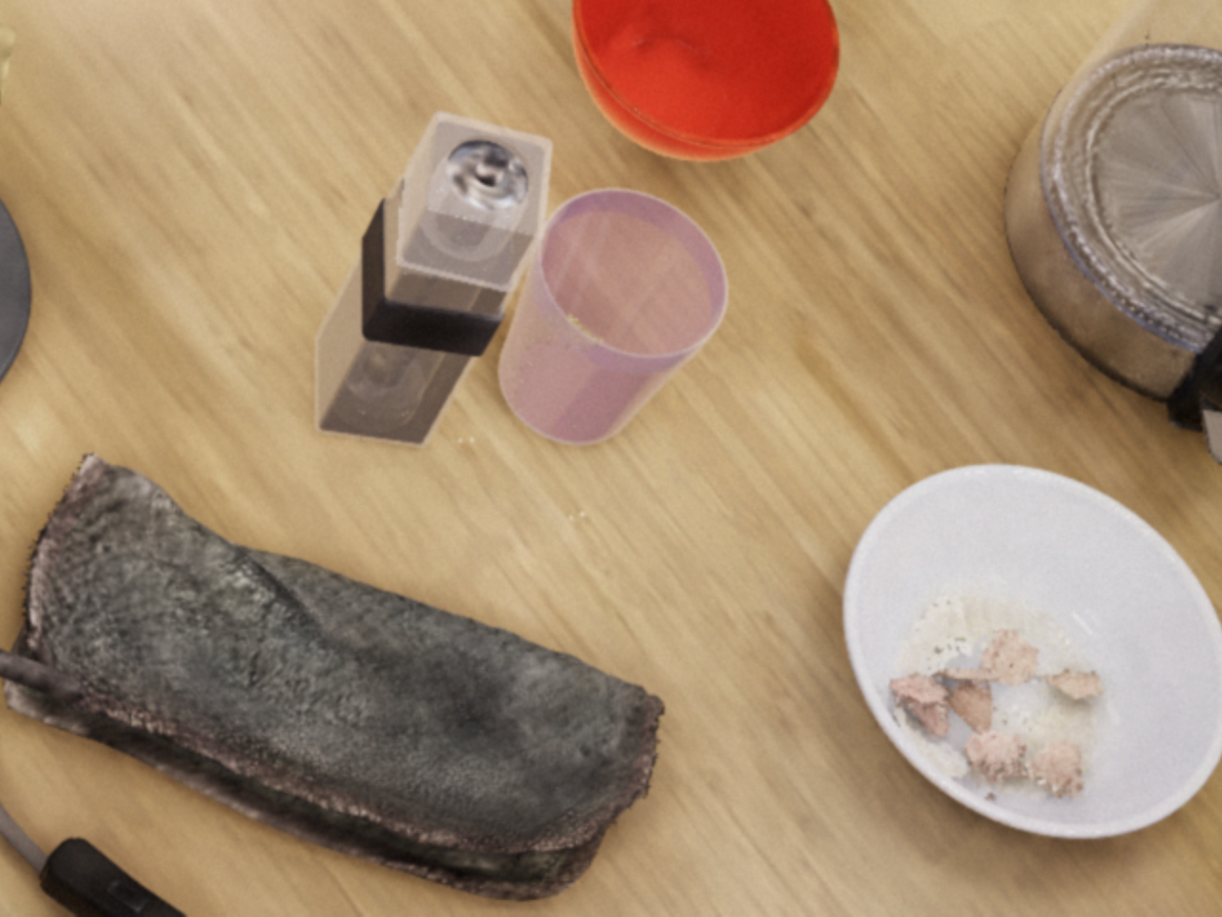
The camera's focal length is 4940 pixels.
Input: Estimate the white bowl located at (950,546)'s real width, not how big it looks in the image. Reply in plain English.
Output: The width of the white bowl located at (950,546) is about 0.16 m.
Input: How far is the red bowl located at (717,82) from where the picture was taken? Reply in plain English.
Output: Measured from the camera, the red bowl located at (717,82) is 1.97 m away.
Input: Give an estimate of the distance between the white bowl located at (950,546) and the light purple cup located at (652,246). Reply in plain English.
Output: The vector from the white bowl located at (950,546) to the light purple cup located at (652,246) has a length of 0.16 m.
